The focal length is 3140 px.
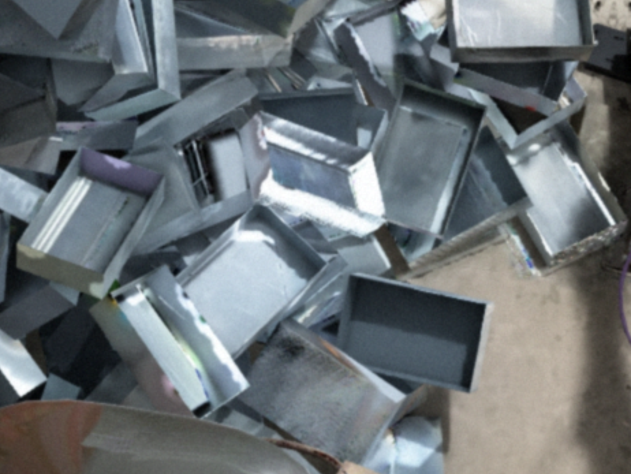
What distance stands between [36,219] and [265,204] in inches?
13.31

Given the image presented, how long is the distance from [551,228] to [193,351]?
0.63 metres

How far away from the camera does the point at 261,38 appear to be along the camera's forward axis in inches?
173.08

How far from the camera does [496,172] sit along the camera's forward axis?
4627mm

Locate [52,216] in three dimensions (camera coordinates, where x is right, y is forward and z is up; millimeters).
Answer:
(-359, 4293, 28)

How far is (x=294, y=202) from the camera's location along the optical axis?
4.38 meters

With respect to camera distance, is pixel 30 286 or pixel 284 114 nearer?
pixel 30 286

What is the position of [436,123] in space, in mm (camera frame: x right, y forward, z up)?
(177, 4603, 166)

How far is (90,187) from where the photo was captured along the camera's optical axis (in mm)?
4334

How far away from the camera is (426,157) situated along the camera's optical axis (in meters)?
4.60

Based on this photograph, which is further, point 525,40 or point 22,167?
point 525,40

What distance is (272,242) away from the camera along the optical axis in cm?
441.2

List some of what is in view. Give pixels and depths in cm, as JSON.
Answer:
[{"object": "open metal box", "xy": [428, 349], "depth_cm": 443.0}]

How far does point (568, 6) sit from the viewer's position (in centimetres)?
456.4

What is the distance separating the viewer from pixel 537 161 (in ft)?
15.38

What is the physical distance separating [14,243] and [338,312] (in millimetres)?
482

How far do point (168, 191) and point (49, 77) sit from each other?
231mm

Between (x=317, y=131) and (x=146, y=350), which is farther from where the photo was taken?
(x=317, y=131)
